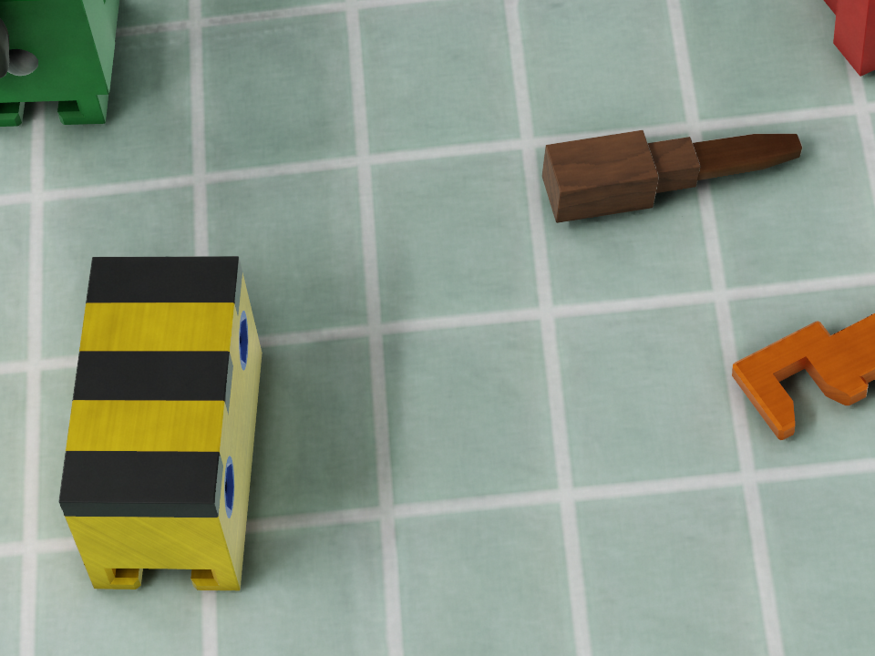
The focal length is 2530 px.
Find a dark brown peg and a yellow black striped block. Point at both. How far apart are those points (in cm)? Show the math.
Dark brown peg: pixel (605, 189), depth ~ 57.0 cm
Yellow black striped block: pixel (182, 463), depth ~ 51.3 cm
Difference in the image plane ~ 11.0 cm
Depth difference = 57.0 - 51.3 = 5.7 cm
Distance = sqrt(difference in the image plane**2 + depth difference**2) = sqrt(11.0**2 + 5.7**2) = 12.4 cm
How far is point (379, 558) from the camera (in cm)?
54.0
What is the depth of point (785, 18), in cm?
60.6
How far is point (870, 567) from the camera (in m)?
0.527
